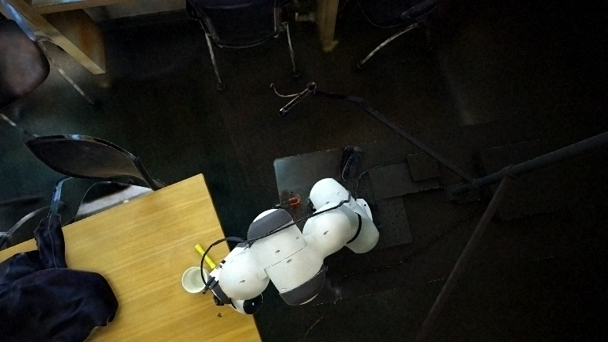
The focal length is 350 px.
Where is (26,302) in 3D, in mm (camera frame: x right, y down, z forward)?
(-1045, 493, 1323)

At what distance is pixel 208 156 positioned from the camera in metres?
2.272

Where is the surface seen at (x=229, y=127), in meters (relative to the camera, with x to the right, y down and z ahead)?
(-0.492, -0.284, 2.313)

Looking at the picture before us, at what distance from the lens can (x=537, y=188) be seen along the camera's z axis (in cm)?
143.9

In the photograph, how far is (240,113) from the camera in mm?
2333

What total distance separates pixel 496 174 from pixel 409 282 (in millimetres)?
557

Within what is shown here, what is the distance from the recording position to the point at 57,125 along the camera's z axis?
7.561ft

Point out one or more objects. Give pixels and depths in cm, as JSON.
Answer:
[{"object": "chair", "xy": [84, 161], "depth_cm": 148.1}]

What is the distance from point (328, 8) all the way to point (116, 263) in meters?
1.775

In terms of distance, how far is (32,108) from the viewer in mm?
2327

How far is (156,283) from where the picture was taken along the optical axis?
1.408m

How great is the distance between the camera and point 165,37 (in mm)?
2442

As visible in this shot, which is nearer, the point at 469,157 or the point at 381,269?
the point at 381,269

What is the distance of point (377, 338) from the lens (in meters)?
2.059

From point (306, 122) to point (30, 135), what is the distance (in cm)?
174.8

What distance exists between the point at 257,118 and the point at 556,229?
5.627ft

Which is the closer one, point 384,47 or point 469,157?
point 469,157

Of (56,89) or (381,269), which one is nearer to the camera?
(381,269)
